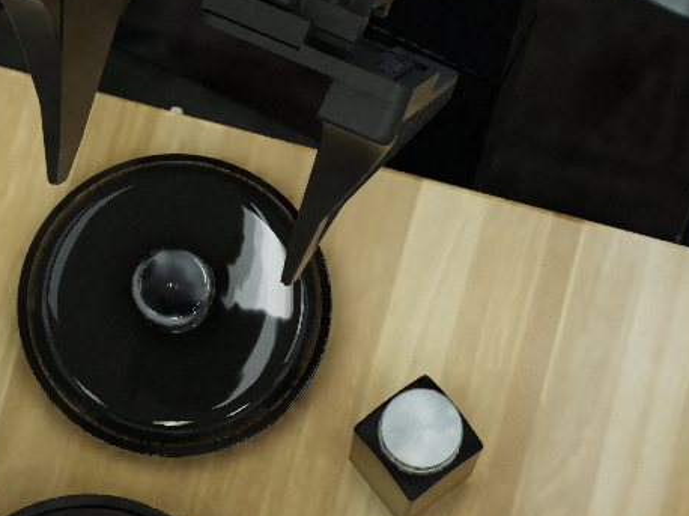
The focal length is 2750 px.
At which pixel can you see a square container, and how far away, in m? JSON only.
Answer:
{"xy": [440, 447], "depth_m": 0.992}

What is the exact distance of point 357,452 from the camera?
3.385 ft

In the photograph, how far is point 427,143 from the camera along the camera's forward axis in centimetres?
152.2

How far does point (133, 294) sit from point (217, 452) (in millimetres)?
71

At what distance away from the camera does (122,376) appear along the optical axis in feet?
3.432

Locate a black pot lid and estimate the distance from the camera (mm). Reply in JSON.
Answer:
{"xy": [112, 306], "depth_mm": 1053}

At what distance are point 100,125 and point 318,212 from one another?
1.052ft

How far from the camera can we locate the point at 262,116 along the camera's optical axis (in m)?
1.798

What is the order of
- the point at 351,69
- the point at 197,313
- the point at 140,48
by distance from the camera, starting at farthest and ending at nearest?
the point at 140,48, the point at 197,313, the point at 351,69

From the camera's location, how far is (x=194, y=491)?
105.3cm

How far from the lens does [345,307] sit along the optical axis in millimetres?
1075

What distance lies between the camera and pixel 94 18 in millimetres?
800

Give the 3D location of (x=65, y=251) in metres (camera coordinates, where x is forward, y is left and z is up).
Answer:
(1.060, 0.108, 0.002)

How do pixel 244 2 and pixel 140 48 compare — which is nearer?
pixel 244 2

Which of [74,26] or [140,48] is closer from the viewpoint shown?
[74,26]

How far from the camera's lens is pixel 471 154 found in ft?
4.939

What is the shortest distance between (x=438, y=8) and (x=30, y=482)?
394 millimetres

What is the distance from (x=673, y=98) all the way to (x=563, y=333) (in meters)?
0.839

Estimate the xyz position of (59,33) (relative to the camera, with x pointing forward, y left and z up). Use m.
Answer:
(0.772, 0.080, 0.063)
